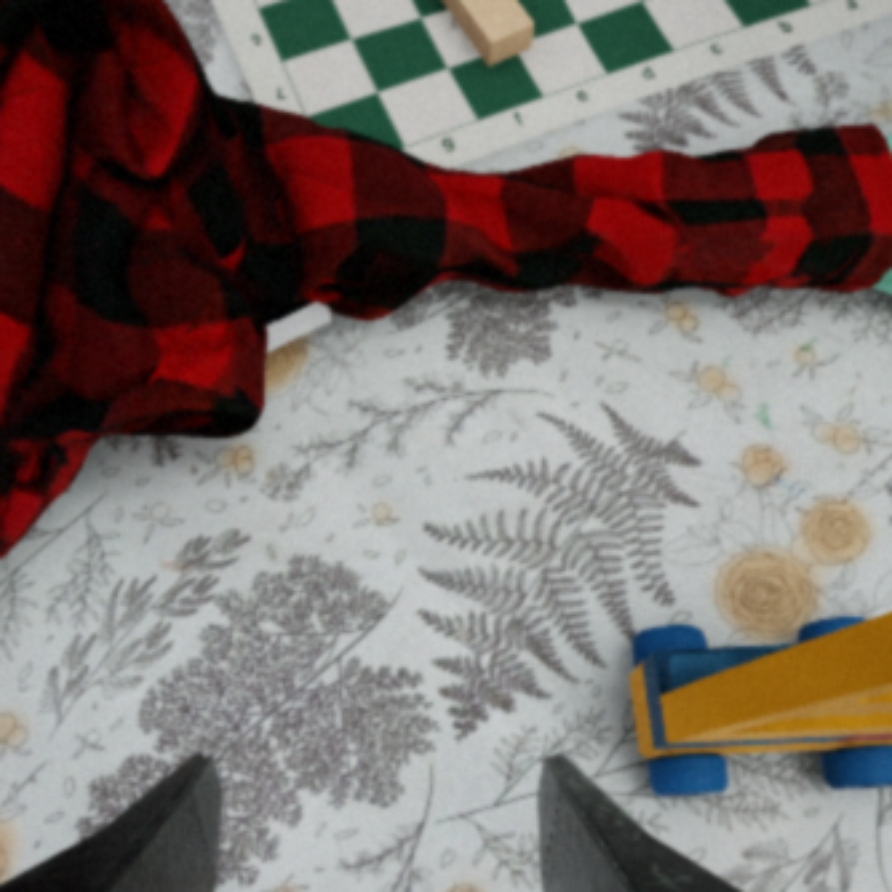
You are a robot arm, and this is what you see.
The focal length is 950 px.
### Left/right offset of the colourful toy block vehicle with respect to the end effector?
0.131 m right

### How far are the fingers' ends from the point at (78, 228)?
about 0.268 m

### Determine how far the end effector tips are from the point at (650, 220).
about 0.312 m

### How far does the TCP still need to travel forward to reach the level of the colourful toy block vehicle?
about 0.073 m

### Would the hand remain short of the point at (682, 685) following a 0.06 m forward move along its axis? True or false?
true

